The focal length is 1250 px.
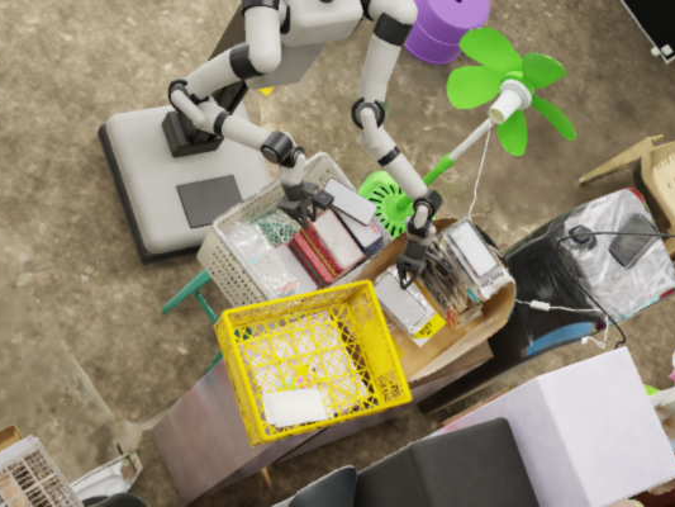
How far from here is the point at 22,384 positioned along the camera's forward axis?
3702 mm

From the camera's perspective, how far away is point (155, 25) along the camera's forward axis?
432.5cm

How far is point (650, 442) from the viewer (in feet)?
8.64

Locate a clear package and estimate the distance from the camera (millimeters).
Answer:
[403,314], 3375 millimeters

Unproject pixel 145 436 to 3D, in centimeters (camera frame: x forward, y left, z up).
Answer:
(378.4, 58.3, -55.4)

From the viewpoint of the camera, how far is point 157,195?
3883mm

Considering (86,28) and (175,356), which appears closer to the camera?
(175,356)

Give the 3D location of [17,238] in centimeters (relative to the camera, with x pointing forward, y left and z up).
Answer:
(385.9, 99.0, 4.5)

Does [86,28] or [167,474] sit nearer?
[167,474]

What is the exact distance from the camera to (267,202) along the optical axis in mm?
3436

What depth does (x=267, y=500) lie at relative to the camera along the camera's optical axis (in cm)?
385.7

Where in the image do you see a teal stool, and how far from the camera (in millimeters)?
[199, 278], 3684 millimeters

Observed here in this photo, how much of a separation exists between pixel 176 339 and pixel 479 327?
101.5 centimetres

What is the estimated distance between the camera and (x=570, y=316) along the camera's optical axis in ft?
11.03

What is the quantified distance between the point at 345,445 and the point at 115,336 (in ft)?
2.66

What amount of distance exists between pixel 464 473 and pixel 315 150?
1.99 m

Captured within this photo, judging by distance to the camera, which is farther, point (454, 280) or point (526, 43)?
point (526, 43)

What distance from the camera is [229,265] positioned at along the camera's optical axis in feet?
10.75

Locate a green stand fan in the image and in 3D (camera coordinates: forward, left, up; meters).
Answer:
[519, 89], at (3.694, -0.538, 0.483)

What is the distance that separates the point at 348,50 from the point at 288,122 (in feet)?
1.37

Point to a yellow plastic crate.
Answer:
(365,339)
